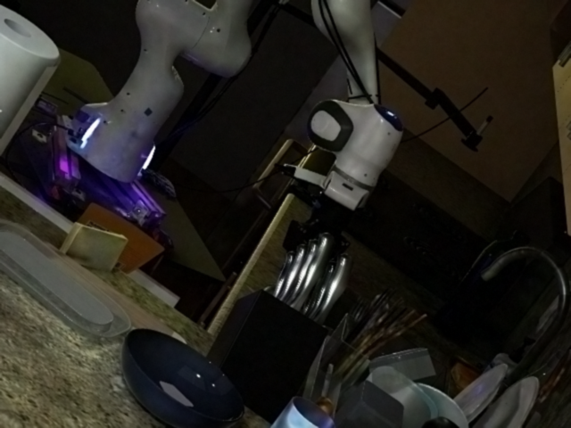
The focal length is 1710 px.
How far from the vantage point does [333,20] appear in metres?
3.168

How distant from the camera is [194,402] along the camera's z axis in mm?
2346

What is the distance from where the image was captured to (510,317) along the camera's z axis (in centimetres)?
400.9

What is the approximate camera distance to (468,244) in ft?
15.055

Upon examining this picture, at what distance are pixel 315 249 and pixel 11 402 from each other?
0.754 m

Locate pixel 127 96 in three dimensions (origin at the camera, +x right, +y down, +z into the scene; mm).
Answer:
(-319, -236, 3440)

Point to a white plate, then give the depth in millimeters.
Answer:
(486, 386), 2988 millimeters

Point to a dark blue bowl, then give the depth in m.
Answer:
[213,401], 2.350 m

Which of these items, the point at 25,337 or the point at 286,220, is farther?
the point at 286,220

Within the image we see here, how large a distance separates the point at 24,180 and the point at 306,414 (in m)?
1.237

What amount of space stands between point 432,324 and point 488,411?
862mm

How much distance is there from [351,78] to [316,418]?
109.8 centimetres

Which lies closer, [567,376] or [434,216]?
[567,376]

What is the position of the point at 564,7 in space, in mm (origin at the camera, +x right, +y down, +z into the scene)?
(745, -552, 4558)

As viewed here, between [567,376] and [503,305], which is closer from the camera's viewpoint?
[567,376]

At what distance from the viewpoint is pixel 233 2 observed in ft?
11.007

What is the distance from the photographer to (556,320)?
130.98 inches

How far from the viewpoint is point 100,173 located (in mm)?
3609

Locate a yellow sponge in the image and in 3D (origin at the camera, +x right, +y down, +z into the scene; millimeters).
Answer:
[77, 242], at (-344, 48, 2817)

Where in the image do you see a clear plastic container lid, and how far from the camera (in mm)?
[15, 248], 2394 mm

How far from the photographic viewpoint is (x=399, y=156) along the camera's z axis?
5049mm
